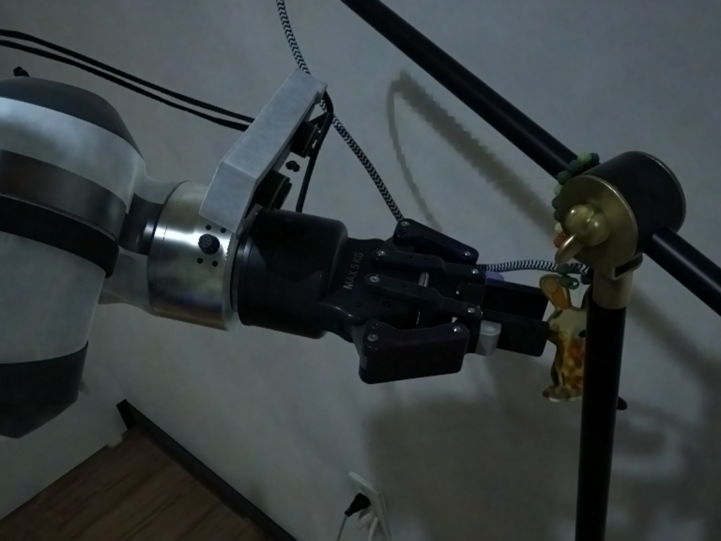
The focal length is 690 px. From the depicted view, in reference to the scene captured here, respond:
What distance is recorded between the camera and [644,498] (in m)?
0.71

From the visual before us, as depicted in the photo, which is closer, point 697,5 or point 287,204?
point 697,5

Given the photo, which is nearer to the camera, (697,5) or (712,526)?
(697,5)

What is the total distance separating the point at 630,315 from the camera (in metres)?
0.61

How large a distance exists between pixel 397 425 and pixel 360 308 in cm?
62.3

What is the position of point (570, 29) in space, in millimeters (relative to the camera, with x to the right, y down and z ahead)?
(153, -176, 515)

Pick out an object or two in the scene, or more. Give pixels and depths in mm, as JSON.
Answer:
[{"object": "black floor lamp", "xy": [623, 187], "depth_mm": 307}]

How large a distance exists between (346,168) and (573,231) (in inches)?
18.92

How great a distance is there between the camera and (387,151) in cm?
71.3

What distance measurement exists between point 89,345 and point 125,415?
274 millimetres

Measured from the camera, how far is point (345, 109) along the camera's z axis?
0.73 m

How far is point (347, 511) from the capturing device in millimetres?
1128

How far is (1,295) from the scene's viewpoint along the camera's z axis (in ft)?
0.99

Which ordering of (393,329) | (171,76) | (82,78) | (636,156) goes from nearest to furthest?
(636,156) → (393,329) → (171,76) → (82,78)

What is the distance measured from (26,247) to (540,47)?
1.322 ft

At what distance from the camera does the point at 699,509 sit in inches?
26.12

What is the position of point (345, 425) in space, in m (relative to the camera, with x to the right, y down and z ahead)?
(-0.025, 0.246, 1.095)

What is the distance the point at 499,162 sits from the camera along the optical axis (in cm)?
62.0
